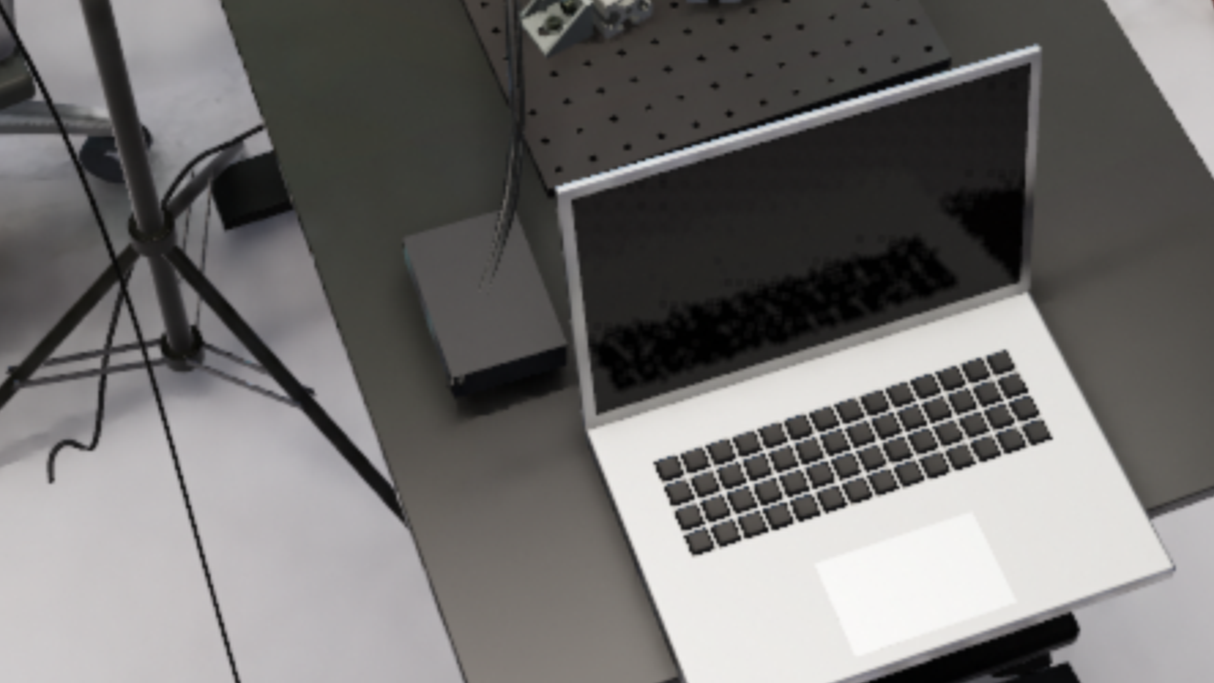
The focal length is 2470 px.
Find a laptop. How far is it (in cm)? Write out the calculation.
Location: (868, 285)
Opposite edges: (777, 123), (935, 658)
Apparent span = √((935 − 777)² + (658 − 123)²) = 558 px
Physical span ≈ 33.6 cm
Distance from the camera = focal length × physical span ÷ apparent span = 2470 × 33.6 ÷ 558 = 148.7 cm
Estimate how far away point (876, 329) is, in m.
1.593
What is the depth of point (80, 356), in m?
2.331
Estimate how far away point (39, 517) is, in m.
2.355
